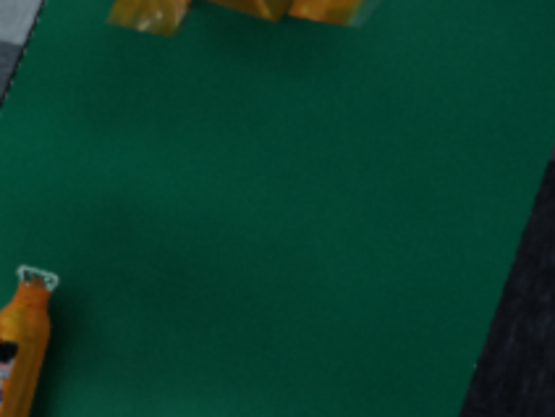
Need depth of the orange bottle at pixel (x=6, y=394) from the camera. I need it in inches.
38.6 inches
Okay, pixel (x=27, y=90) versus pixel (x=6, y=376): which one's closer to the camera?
Pixel (x=6, y=376)
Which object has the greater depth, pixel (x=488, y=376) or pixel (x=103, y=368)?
Pixel (x=488, y=376)
